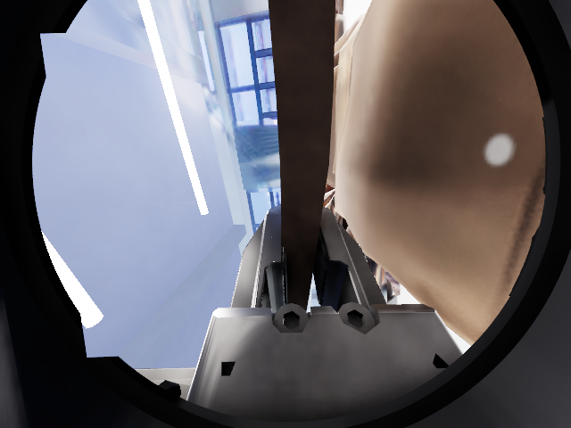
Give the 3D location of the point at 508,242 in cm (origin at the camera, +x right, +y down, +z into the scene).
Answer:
(17.5, 2.3, 14.9)

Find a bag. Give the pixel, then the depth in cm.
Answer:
[301,202], 5.6 cm

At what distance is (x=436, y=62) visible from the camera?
7.10 inches

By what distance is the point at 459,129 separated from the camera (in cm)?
17.2

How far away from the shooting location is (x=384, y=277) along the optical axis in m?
0.50

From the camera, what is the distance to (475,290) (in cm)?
17.8

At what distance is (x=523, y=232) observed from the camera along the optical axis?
0.14 meters

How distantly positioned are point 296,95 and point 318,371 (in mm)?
51

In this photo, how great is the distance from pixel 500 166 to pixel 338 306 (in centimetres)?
18.4

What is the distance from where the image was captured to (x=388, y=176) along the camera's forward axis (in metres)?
0.25

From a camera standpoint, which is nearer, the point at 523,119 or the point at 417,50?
the point at 523,119

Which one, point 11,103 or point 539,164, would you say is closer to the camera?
point 11,103

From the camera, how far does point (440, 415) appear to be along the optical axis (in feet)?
0.04

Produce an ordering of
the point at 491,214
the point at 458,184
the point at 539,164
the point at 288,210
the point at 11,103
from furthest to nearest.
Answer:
1. the point at 458,184
2. the point at 491,214
3. the point at 539,164
4. the point at 288,210
5. the point at 11,103

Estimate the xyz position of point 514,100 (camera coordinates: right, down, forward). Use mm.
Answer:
(163, -81, 135)

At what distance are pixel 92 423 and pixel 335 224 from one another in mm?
69

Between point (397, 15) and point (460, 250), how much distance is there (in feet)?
0.88

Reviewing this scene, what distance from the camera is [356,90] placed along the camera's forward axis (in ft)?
1.00
